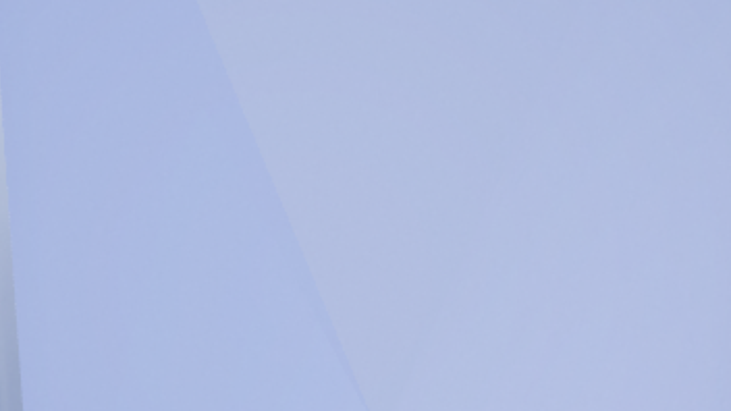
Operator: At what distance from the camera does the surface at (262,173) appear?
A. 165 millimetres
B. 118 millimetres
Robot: A. 165 millimetres
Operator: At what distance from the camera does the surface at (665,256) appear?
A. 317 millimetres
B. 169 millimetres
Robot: B. 169 millimetres
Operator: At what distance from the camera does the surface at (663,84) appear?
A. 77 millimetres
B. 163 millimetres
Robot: B. 163 millimetres
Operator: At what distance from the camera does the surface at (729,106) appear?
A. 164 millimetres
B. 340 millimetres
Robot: A. 164 millimetres
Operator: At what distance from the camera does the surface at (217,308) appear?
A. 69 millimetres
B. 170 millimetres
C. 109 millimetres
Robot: B. 170 millimetres
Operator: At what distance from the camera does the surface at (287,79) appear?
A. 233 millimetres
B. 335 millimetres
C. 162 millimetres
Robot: C. 162 millimetres
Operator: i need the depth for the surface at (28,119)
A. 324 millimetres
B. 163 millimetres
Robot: B. 163 millimetres
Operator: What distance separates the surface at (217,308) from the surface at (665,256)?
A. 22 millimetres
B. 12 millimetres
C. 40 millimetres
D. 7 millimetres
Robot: C. 40 millimetres
